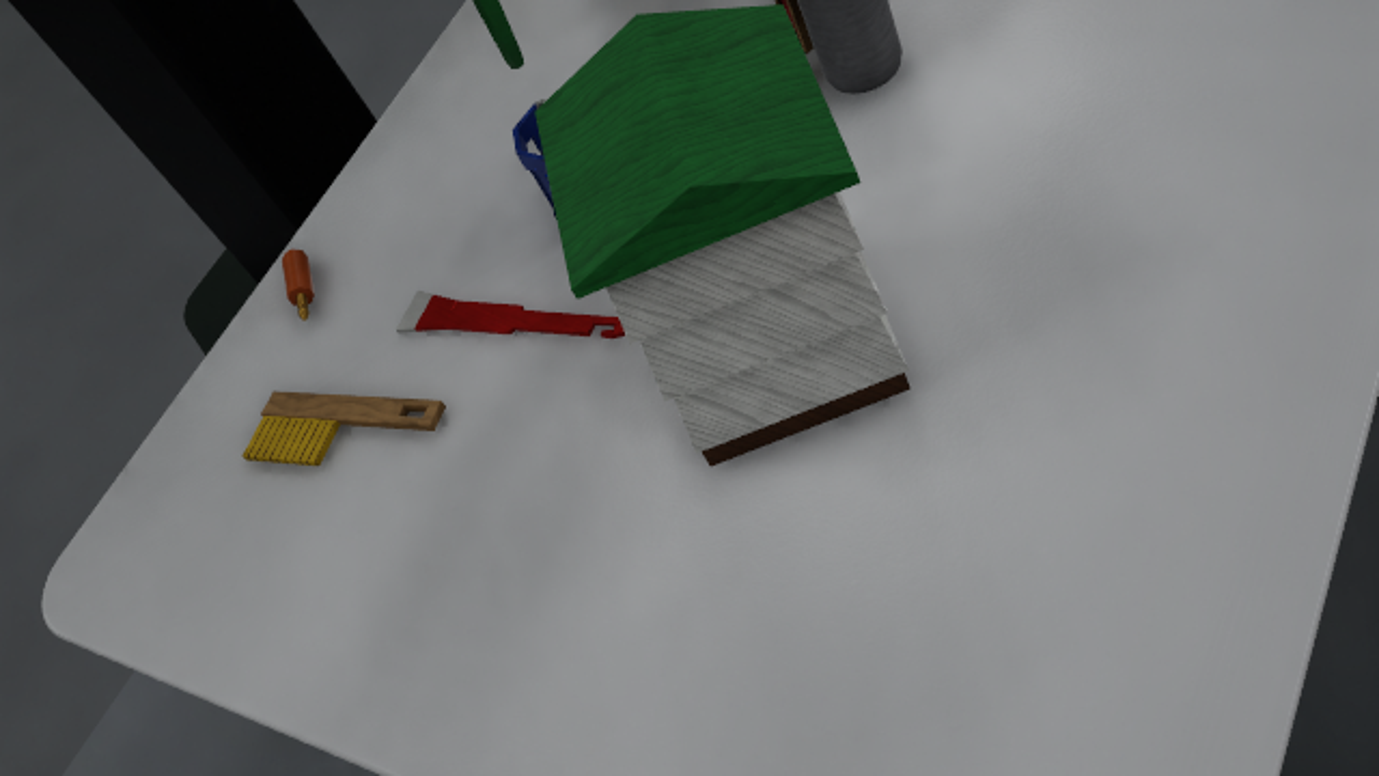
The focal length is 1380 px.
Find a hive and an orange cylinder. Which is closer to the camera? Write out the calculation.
Hive: at (759, 302), depth ≈ 55.5 cm
Orange cylinder: at (291, 270), depth ≈ 79.5 cm
Comparison: 55.5 < 79.5
Answer: hive
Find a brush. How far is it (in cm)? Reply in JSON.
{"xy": [296, 421], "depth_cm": 73.1}
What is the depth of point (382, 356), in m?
0.746
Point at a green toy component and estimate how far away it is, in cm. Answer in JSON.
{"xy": [511, 52], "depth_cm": 71.3}
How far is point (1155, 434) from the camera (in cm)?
55.8
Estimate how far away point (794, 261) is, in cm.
53.9
